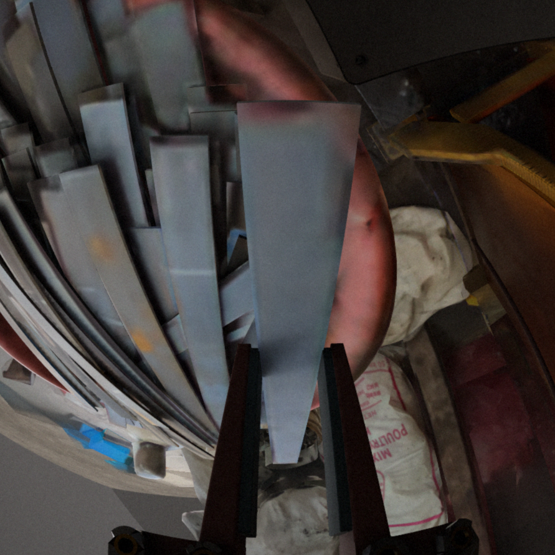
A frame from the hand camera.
[request] The point at (129, 289) vs the blank metal strip at (274, 144): is the first one farther from the camera?
[A] Yes [B] No
[reply] A
[request] How much distance separates the camera from the heaped metal strip at (184, 200)?
[A] 2.1 inches [B] 4.2 inches
[reply] B
[request] Is the point at (211, 444) nearer the camera than the point at (399, 224) is?
[A] No [B] Yes
[reply] B
[request] What depth does the camera see the point at (116, 71) at?
[A] 3.4 inches [B] 0.8 inches [C] 1.6 inches [D] 0.4 inches
[reply] A
[request] Using depth, how far is the heaped metal strip at (184, 200) from the blank metal strip at (274, 144)?
[A] 2.6 inches [B] 1.4 inches
[reply] A
[request] camera to the point at (236, 142) distance pls
[A] 4.0 inches [B] 5.8 inches
[reply] A
[request] From this vantage point, how far off is the point at (301, 161)?
[A] 1.2 inches [B] 2.1 inches
[reply] B
